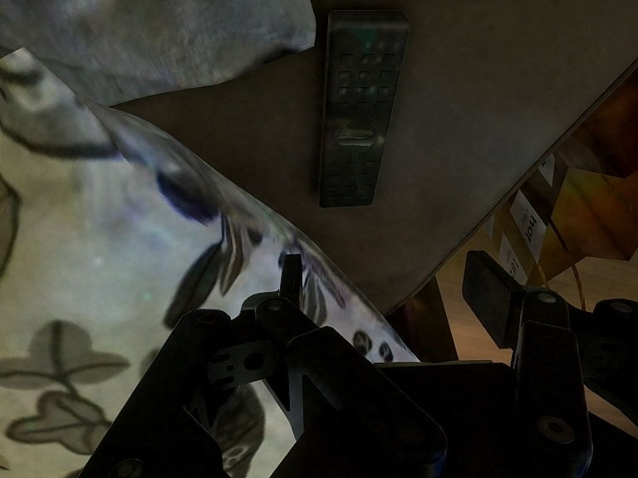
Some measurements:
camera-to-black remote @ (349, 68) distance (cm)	27
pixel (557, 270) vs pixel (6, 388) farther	pixel (557, 270)
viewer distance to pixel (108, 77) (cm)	27
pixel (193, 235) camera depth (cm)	15
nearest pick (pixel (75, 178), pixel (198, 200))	pixel (75, 178)
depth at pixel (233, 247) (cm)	18
